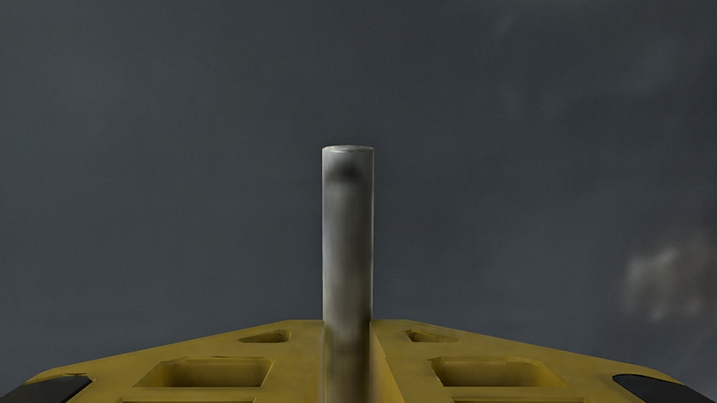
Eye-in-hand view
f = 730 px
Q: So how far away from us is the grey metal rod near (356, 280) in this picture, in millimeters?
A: About 88 mm.
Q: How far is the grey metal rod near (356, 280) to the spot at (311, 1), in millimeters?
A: It's about 68 mm.
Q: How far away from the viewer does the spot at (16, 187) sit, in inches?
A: Somewhere near 5.4 in.
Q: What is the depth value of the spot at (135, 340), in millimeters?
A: Maybe 146 mm.
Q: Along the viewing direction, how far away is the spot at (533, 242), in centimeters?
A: I'd estimate 15.2 cm.
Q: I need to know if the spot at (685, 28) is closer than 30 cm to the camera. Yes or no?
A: yes
